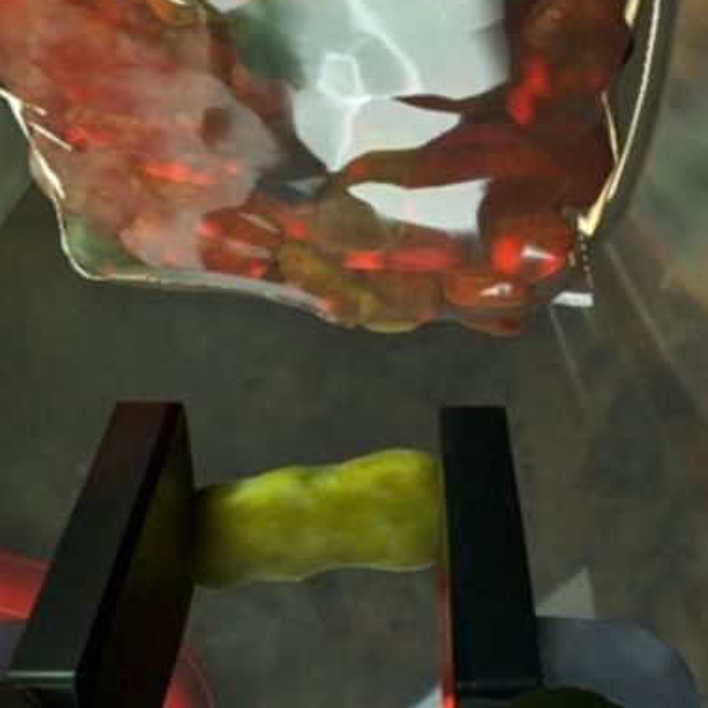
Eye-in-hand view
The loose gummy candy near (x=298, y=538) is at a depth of 0.117 m.
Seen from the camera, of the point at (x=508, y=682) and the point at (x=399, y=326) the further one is the point at (x=399, y=326).
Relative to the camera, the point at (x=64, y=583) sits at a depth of 0.094 m.
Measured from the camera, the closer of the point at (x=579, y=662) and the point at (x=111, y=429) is the point at (x=579, y=662).
